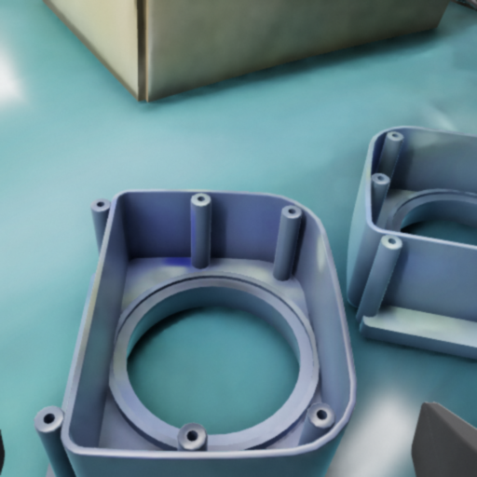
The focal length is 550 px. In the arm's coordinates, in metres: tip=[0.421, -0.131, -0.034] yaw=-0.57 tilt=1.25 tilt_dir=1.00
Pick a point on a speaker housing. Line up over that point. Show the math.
Speaker housing: pixel (204, 246)
Where the gripper would land: (209, 471)
Error right in the picture ~ -0.004 m
Error up in the picture ~ 0.064 m
Picture right, in the arm's axes = (cos(yaw), sin(yaw)) = (cos(-0.57), sin(-0.57)) = (0.842, -0.540)
Picture up, in the arm's axes = (-sin(yaw), cos(yaw)) = (0.540, 0.842)
Move = error right * picture right + error up * picture up = -0.004 * (0.842, -0.540) + 0.064 * (0.540, 0.842) = (0.031, 0.056) m
Goal = tip + move = (0.421, -0.131) + (0.031, 0.056) = (0.452, -0.075) m
Length of the move = sqrt(0.031**2 + 0.056**2) = 0.064 m
Lined up to begin with (within 0.02 m)? 0.064 >= 0.02, so no
